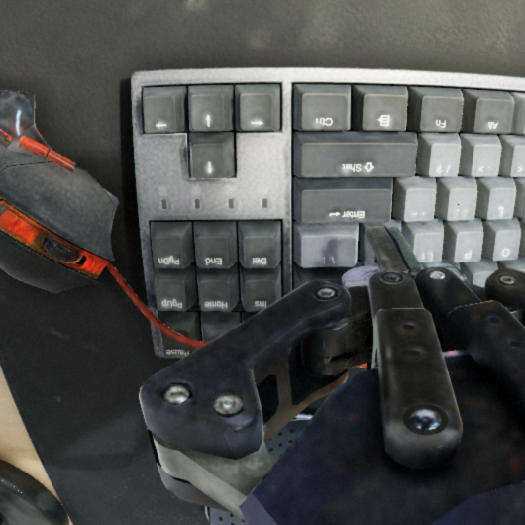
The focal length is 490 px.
How far away from the viewer does the black desk lamp at pixel column 8, row 519 sit? A rough figure will do. Don't use digits.
twenty-eight centimetres

Which side of the fingers is the black desk lamp at pixel column 8, row 519 on, and how far over? A rough figure will do. Don't use digits.
twenty-six centimetres to the left

Determine how far the end effector tips are from the red cable at pixel column 133, row 295. A rough figure will do. Don't use digits.
twelve centimetres

Determine the vertical component, in the gripper camera image, of the black desk lamp at pixel column 8, row 519's offset from the gripper's pointing line. A rough figure will do. Don't use digits.
twenty-six centimetres down

